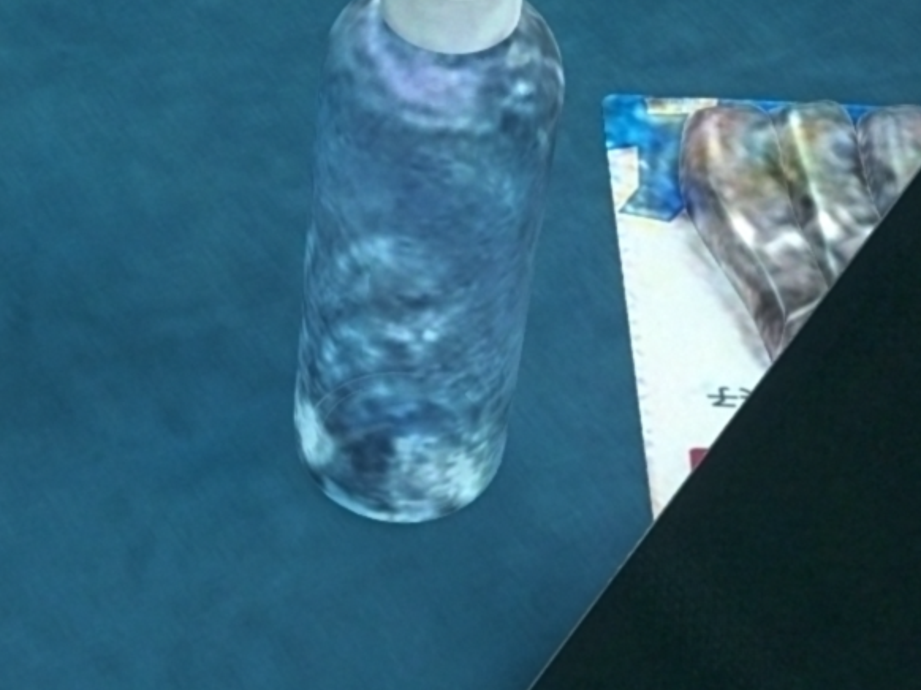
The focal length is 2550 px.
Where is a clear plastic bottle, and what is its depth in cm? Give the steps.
Position in the image: (450, 285)
Opposite edges: (305, 242), (534, 269)
Apparent size = √((534 - 305)² + (269 - 242)²) = 231 px
True size ≈ 5.6 cm
Depth = focal length · true size / apparent size = 2550 · 5.6 / 231 = 61.8 cm
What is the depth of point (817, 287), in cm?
72.1
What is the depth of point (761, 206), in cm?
74.1
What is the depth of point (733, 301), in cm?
73.3
